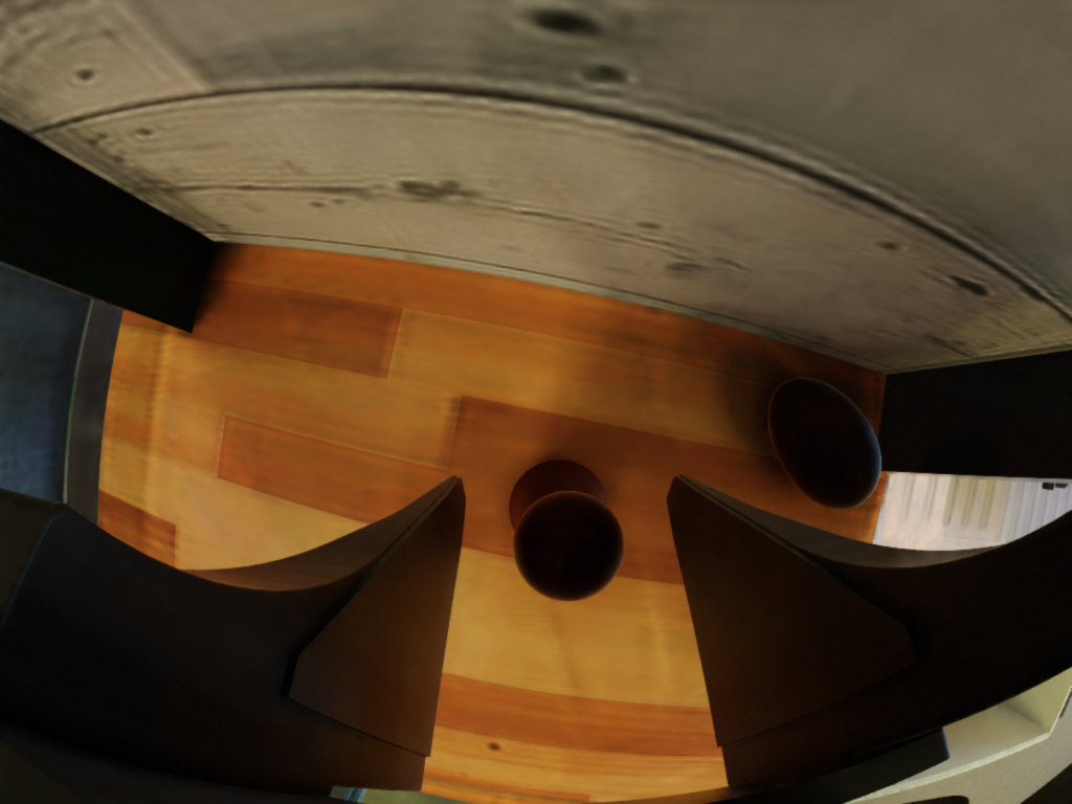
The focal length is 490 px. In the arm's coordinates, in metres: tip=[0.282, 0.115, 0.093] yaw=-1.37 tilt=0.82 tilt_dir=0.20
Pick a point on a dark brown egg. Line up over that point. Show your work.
Dark brown egg: pixel (808, 408)
Where the gripper would land: (559, 468)
Error right in the picture ≈ 0.089 m
Error up in the picture ≈ 0.022 m
Picture right, in the arm's axes = (cos(yaw), sin(yaw)) = (cos(-1.37), sin(-1.37)) = (0.199, -0.980)
Picture up, in the arm's axes = (-sin(yaw), cos(yaw)) = (0.980, 0.199)
Move = error right * picture right + error up * picture up = 0.089 * (0.199, -0.980) + 0.022 * (0.980, 0.199) = (0.039, -0.083) m
New position = tip + move = (0.282, 0.115) + (0.039, -0.083) = (0.321, 0.032) m
Length of the move = sqrt(0.039^2 + (-0.083)^2) = 0.092 m
Lined up to begin with (within 0.02 m)? 0.092 >= 0.02, so no
